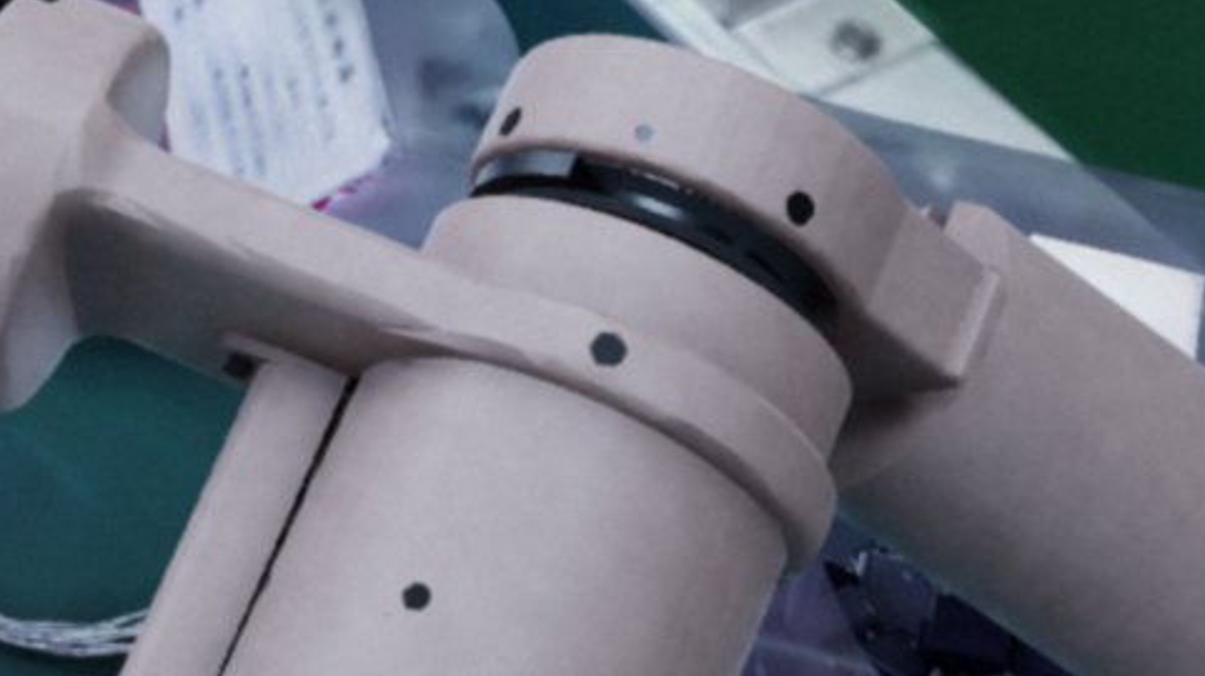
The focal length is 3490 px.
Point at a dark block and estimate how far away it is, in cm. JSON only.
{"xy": [943, 634], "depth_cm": 66.1}
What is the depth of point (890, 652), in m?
0.664
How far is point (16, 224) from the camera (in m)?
0.442
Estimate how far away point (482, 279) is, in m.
0.437
